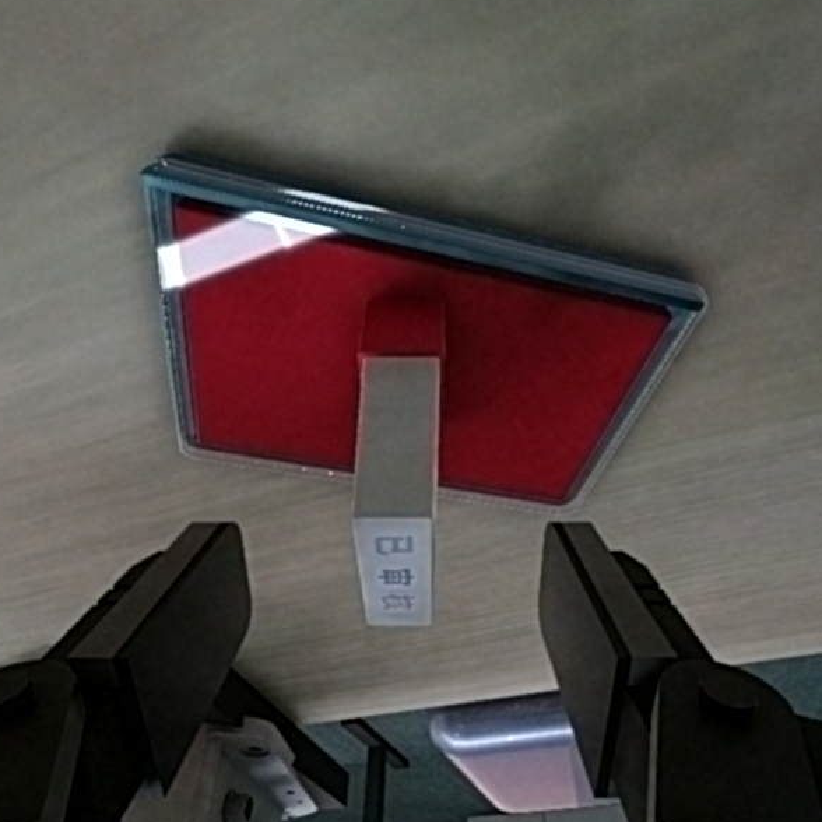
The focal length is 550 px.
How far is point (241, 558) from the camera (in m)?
0.096
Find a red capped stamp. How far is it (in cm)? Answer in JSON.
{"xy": [400, 414], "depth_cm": 10.2}
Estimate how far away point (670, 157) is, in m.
0.116
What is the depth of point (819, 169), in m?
0.118
